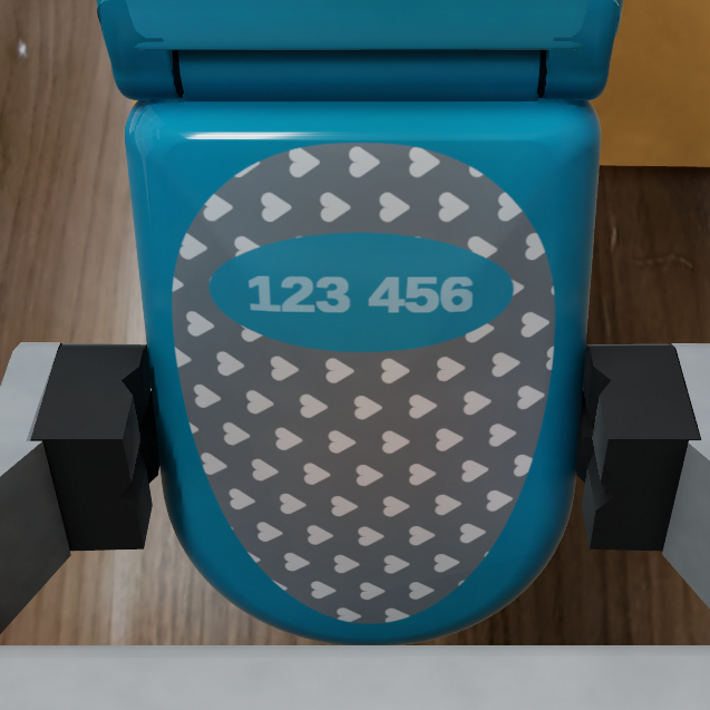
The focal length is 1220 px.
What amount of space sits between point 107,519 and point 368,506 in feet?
0.095

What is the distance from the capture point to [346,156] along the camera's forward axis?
11.9 cm

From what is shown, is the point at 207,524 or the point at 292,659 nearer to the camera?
the point at 292,659

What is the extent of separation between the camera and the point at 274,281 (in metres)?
0.125

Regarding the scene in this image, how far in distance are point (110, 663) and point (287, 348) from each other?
0.043 m

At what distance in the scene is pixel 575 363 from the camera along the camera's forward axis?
0.441 ft

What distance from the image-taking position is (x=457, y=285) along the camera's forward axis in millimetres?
125

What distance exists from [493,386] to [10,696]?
6.0 cm

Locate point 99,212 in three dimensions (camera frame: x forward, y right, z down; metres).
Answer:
(0.430, -0.090, -0.050)

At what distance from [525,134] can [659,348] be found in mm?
32

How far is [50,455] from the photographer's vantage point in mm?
127

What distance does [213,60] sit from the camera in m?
0.119

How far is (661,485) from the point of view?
0.423 feet

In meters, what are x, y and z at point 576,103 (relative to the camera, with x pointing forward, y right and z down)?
(0.122, 0.022, -0.025)

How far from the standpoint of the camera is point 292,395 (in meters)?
0.132

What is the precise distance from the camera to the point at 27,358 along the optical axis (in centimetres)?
13.5

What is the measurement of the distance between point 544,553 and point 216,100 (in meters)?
0.066

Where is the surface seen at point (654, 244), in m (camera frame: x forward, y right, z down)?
(0.426, 0.105, -0.039)

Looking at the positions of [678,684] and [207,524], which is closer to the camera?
[678,684]
